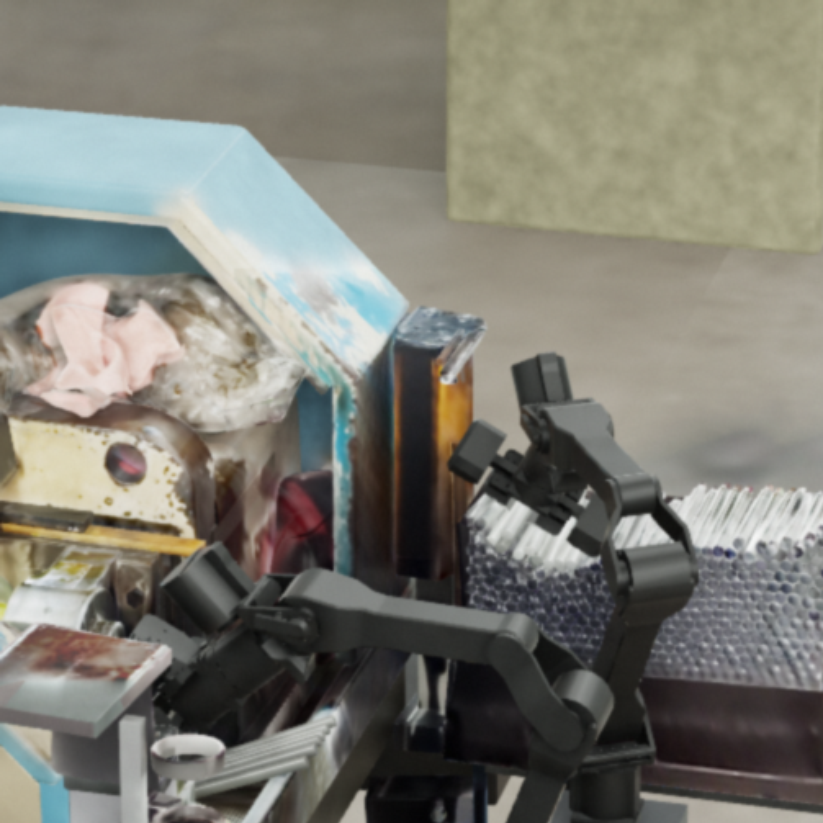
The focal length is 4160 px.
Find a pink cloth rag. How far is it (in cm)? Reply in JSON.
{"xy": [87, 336], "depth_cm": 426.0}
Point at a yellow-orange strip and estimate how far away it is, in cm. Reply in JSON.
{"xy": [174, 544], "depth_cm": 423.2}
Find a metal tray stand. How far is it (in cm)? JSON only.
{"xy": [735, 728], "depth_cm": 443.2}
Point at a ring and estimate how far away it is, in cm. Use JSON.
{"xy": [162, 753], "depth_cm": 342.3}
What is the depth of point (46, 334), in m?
4.307
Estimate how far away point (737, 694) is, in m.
4.419
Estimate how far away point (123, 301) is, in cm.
431.5
